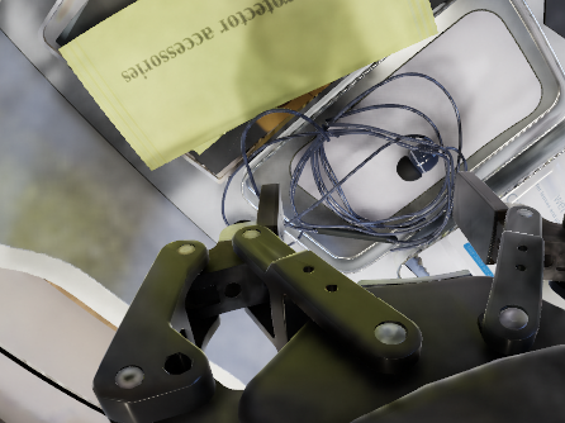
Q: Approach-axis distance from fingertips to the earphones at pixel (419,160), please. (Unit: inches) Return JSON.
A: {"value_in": 0.6}
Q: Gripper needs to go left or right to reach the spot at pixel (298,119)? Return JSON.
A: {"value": "left"}
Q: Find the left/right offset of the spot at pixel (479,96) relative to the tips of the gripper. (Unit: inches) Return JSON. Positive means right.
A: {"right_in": 2.1}
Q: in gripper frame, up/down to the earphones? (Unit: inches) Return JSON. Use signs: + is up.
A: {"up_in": 0.4}
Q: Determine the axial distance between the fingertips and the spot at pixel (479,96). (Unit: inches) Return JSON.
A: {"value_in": 0.7}
